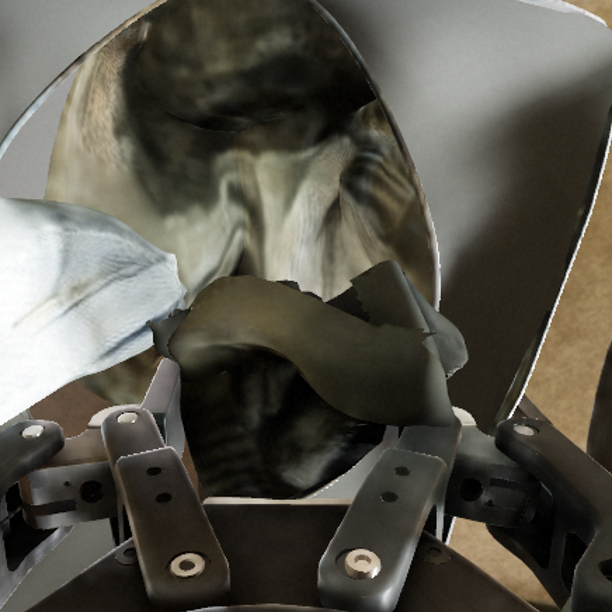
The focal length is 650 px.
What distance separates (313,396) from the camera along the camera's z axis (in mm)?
164

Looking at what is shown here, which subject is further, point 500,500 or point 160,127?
point 160,127

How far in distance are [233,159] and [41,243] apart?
24.6 centimetres

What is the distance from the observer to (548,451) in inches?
5.27

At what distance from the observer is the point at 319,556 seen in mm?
107

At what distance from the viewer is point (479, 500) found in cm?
14.4

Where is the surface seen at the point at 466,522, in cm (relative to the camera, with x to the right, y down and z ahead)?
(24.8, 33.5, 101.0)

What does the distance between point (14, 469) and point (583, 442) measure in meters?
0.981

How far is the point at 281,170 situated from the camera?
52.1 cm

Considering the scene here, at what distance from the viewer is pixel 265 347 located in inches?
6.31

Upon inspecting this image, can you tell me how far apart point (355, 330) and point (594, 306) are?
2.823ft

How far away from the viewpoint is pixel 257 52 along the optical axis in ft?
1.547

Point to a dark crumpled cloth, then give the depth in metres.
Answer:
[376,355], 0.133 metres

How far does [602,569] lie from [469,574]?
21 millimetres

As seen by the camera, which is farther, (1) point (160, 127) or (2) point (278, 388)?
(1) point (160, 127)

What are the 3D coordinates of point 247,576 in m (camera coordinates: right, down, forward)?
(-0.009, 0.042, 0.102)

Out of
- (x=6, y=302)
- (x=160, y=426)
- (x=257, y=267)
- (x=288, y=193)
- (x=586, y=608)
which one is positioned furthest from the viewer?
(x=288, y=193)

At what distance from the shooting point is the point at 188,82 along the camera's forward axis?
0.523 meters
